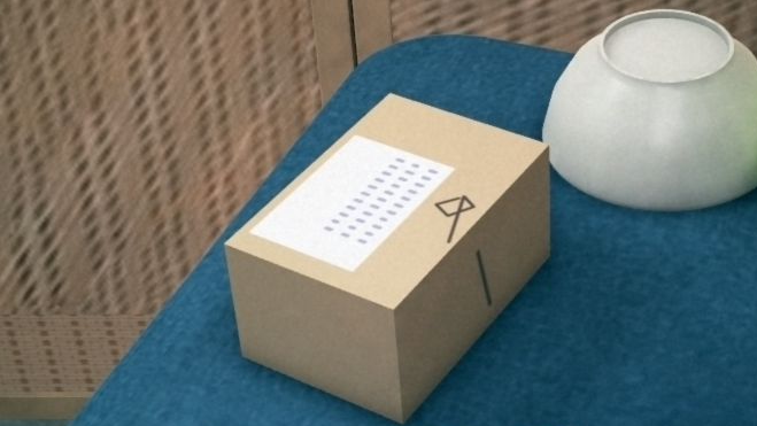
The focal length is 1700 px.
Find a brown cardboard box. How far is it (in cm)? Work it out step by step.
Location: (445, 256)
Opposite edges: (280, 372), (494, 126)
Span in pixels = √((494 − 280)² + (372 − 126)²) = 326 px
True span ≈ 14.0 cm
Distance = focal length × true span / span in pixels = 1700 × 14.0 / 326 = 73.0 cm
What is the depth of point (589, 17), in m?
1.360
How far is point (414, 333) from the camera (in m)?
0.667
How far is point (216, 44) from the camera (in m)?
1.389
